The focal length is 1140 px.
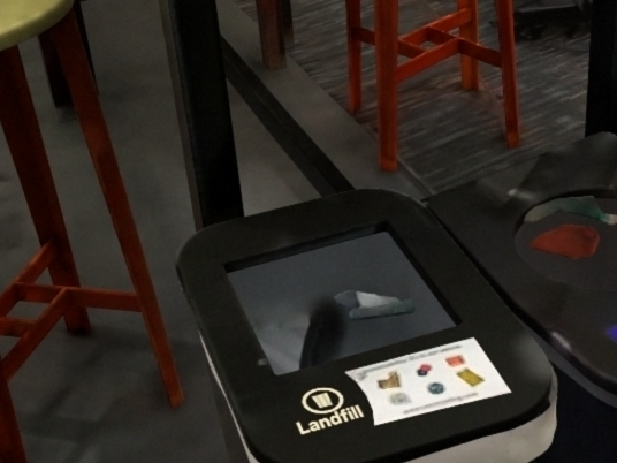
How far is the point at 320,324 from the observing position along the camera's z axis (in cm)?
130.2

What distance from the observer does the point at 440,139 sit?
8.049 feet

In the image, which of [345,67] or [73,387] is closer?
[73,387]

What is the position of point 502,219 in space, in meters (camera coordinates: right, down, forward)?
(0.207, -0.013, 1.206)

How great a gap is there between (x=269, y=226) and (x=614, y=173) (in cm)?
38.8

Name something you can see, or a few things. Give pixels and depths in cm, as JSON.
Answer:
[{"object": "waste bin lid", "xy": [452, 386], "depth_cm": 98.7}, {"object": "red wrapper", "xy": [586, 240], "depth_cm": 120.0}, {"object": "crumpled green trash", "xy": [591, 203], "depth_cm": 122.9}]

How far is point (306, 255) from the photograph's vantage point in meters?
1.26

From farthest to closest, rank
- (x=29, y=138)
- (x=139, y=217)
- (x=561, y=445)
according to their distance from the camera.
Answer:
(x=139, y=217) → (x=29, y=138) → (x=561, y=445)

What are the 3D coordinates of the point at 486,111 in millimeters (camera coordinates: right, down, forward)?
(400, -270, 2547)

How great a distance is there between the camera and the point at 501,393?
97.4 cm

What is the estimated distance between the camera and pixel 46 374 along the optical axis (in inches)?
74.86

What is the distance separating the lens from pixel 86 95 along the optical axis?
1.51 m

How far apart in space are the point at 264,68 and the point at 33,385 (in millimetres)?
1223

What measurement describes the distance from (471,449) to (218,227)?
1.359 ft

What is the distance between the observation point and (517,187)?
125.7cm

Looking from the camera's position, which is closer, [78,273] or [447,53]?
[78,273]

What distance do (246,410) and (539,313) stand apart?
291 mm

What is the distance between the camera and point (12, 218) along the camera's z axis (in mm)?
2344
